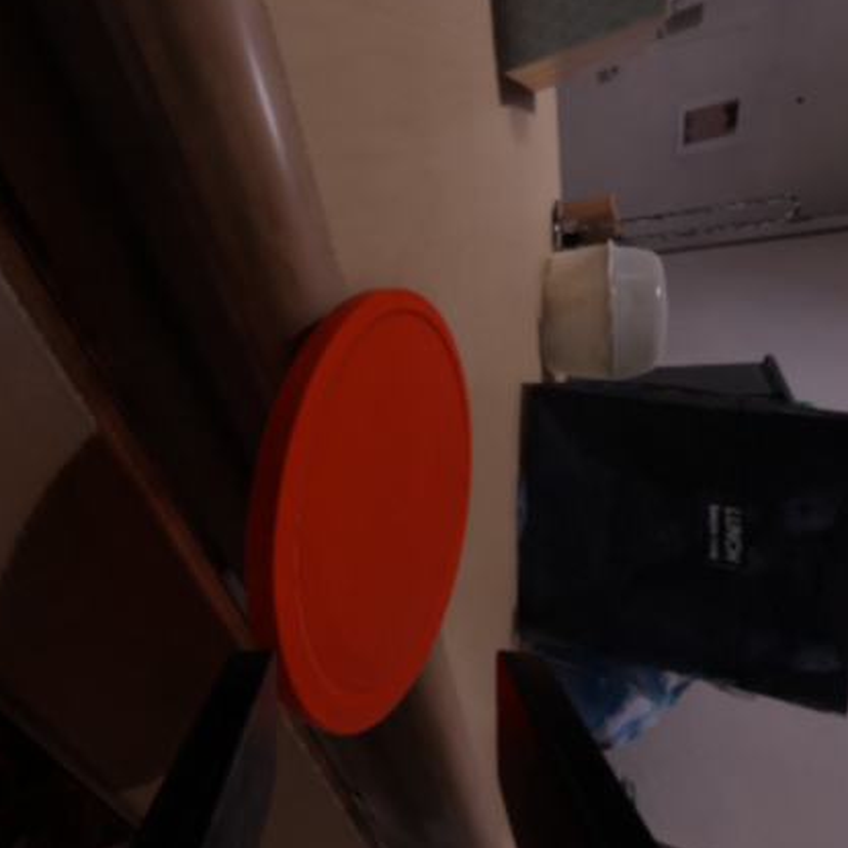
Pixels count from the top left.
(1) Relative to the gripper, where exactly is the red round disc: left/right, above/below, ahead/behind (cm)?
Solution: Left by 0.3 cm / up by 1.0 cm / forward by 6.9 cm.
(2) At what distance from the camera does the dark tote bag at 611,513 appear (cm)?
Solution: 36.7 cm.
(3) Is it a move to the right to line the TCP up with the dark tote bag at 611,513? (Y/N)
Solution: Y.
(4) Would you say the end effector should go up or down, in its camera view, to point directly at the surface at 406,205?
Solution: Up.
(5) how far in front of the tool tip is the surface at 406,205, along the approach
In cm, please.
Solution: 11.2 cm.
(6) Is the surface at 406,205 located on the left relative to the gripper in this image? (Y/N)
Solution: N.
